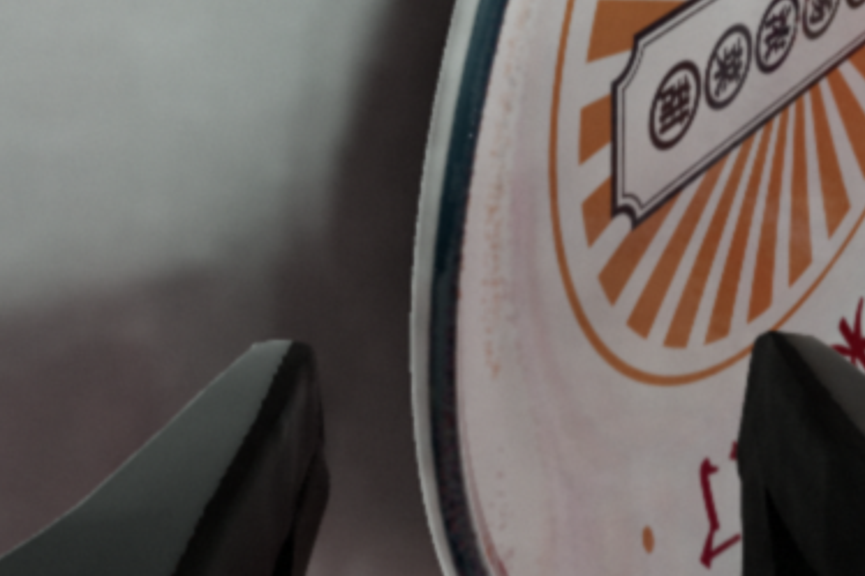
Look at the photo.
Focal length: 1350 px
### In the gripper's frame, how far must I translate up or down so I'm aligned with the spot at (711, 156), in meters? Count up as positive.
-0.024

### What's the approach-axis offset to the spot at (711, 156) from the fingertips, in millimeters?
83

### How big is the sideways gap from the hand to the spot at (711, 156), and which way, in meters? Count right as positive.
0.030

